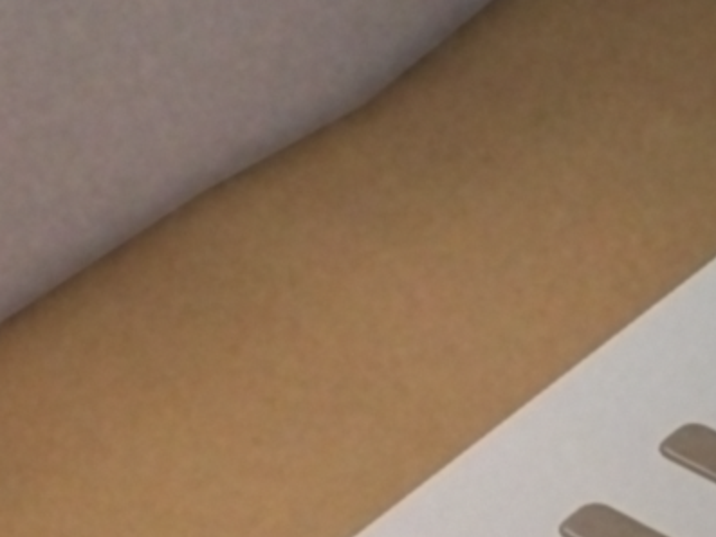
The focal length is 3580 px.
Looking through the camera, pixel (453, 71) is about 0.62 metres away.
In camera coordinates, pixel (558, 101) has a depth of 0.62 metres.
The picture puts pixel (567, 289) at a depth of 0.57 metres.
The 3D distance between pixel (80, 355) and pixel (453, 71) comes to 0.10 metres.
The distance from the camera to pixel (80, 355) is 0.55 metres.
